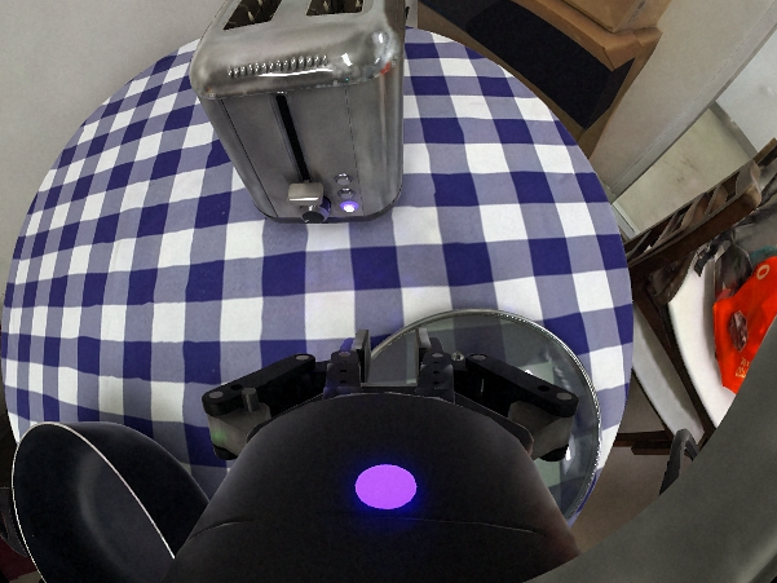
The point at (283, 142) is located 14.9cm from the end effector's fingertips.
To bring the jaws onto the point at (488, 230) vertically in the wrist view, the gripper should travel 6.4cm up.
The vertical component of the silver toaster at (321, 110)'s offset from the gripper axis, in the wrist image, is 13.9cm up.
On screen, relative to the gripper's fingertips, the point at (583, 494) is lower.
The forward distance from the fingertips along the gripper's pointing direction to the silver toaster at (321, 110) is 1.1cm.
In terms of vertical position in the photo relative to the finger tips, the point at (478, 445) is further down.
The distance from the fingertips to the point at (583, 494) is 24.2cm.
